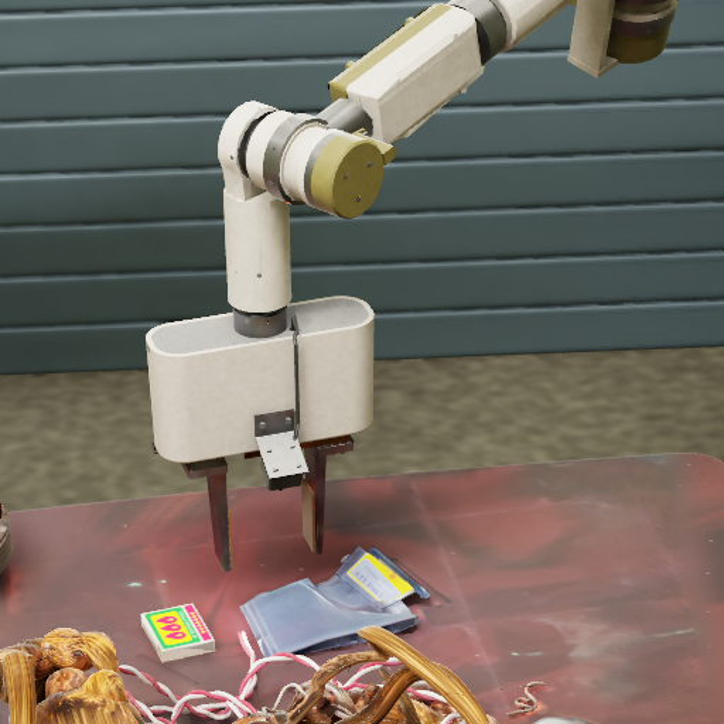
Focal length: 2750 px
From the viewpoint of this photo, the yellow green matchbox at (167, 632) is 1.90 m away.
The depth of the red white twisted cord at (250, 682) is 1.86 m.
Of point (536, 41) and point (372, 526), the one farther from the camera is point (536, 41).
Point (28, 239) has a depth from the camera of 3.64 m.
